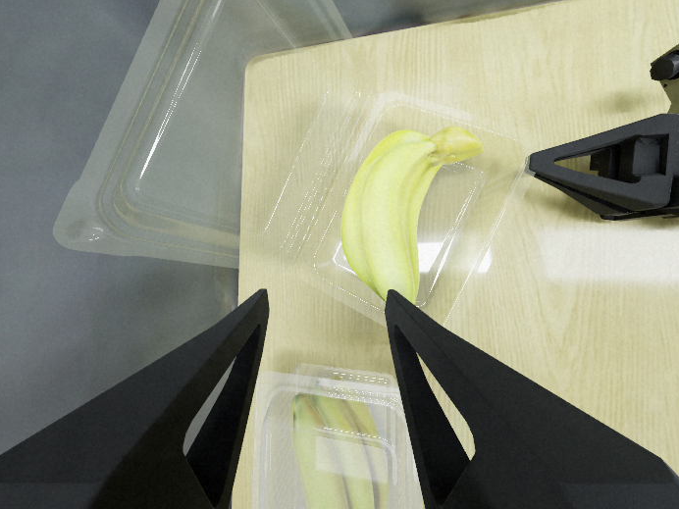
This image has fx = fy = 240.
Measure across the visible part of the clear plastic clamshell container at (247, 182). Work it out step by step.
Physical span ≈ 15.8 cm
Edge pixels: (141, 40), (352, 135)
Span in the image = √((352 - 141)² + (135 - 40)²) = 231 px
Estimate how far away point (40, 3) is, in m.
0.155
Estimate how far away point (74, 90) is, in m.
0.174
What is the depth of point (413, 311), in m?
0.082
